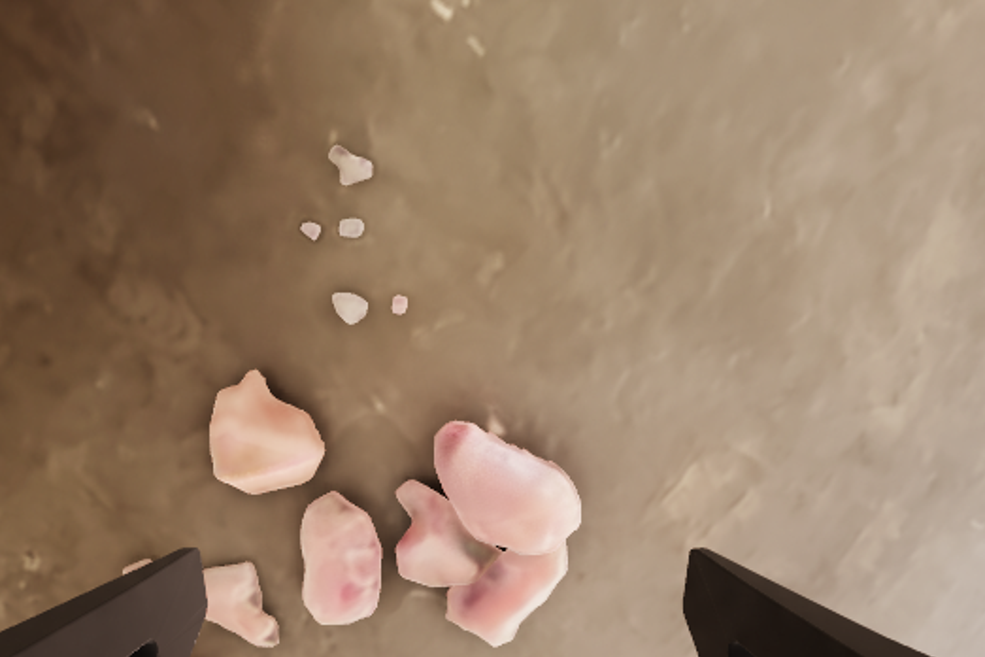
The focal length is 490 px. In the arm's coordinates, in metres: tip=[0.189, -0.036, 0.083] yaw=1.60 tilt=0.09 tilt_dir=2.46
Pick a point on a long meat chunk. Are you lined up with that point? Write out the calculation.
Long meat chunk: pixel (523, 488)
Where the gripper would land: (435, 388)
Error right in the picture ≈ 0.030 m
Error up in the picture ≈ -0.026 m
Picture right, in the arm's axes = (cos(yaw), sin(yaw)) = (cos(1.60), sin(1.60)) = (-0.029, 1.000)
Picture up, in the arm's axes = (-sin(yaw), cos(yaw)) = (-1.000, -0.029)
Move = error right × picture right + error up × picture up = 0.030 × (-0.029, 1.000) + (-0.026) × (-1.000, -0.029) = (0.025, 0.031) m
Goal = tip + move = (0.189, -0.036) + (0.025, 0.031) = (0.214, -0.005) m
Length of the move = √(0.025² + 0.031²) = 0.040 m
Lined up (within 0.02 m)? 0.040 ≥ 0.02, so no
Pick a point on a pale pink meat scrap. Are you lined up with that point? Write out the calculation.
Pale pink meat scrap: pixel (225, 595)
Where the gripper would land: (435, 388)
Error right in the picture ≈ -0.089 m
Error up in the picture ≈ -0.084 m
Picture right, in the arm's axes = (cos(yaw), sin(yaw)) = (cos(1.60), sin(1.60)) = (-0.029, 1.000)
Picture up, in the arm's axes = (-sin(yaw), cos(yaw)) = (-1.000, -0.029)
Move = error right × picture right + error up × picture up = -0.089 × (-0.029, 1.000) + (-0.084) × (-1.000, -0.029) = (0.087, -0.087) m
Goal = tip + move = (0.189, -0.036) + (0.087, -0.087) = (0.276, -0.123) m
Length of the move = √(0.087² + (-0.087)²) = 0.123 m
Lined up (within 0.02 m)? 0.123 ≥ 0.02, so no
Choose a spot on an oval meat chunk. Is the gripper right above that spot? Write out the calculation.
Oval meat chunk: pixel (340, 546)
Where the gripper would land: (435, 388)
Error right in the picture ≈ -0.038 m
Error up in the picture ≈ -0.054 m
Picture right, in the arm's axes = (cos(yaw), sin(yaw)) = (cos(1.60), sin(1.60)) = (-0.029, 1.000)
Picture up, in the arm's axes = (-sin(yaw), cos(yaw)) = (-1.000, -0.029)
Move = error right × picture right + error up × picture up = -0.038 × (-0.029, 1.000) + (-0.054) × (-1.000, -0.029) = (0.055, -0.036) m
Goal = tip + move = (0.189, -0.036) + (0.055, -0.036) = (0.244, -0.072) m
Length of the move = √(0.055² + (-0.036)²) = 0.066 m
Lined up (within 0.02 m)? 0.066 ≥ 0.02, so no
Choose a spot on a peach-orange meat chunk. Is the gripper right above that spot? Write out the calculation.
Peach-orange meat chunk: pixel (265, 450)
Where the gripper would land: (435, 388)
Error right in the picture ≈ -0.063 m
Error up in the picture ≈ -0.016 m
Picture right, in the arm's axes = (cos(yaw), sin(yaw)) = (cos(1.60), sin(1.60)) = (-0.029, 1.000)
Picture up, in the arm's axes = (-sin(yaw), cos(yaw)) = (-1.000, -0.029)
Move = error right × picture right + error up × picture up = -0.063 × (-0.029, 1.000) + (-0.016) × (-1.000, -0.029) = (0.018, -0.063) m
Goal = tip + move = (0.189, -0.036) + (0.018, -0.063) = (0.207, -0.099) m
Length of the move = √(0.018² + (-0.063)²) = 0.066 m
Lined up (within 0.02 m)? 0.066 ≥ 0.02, so no
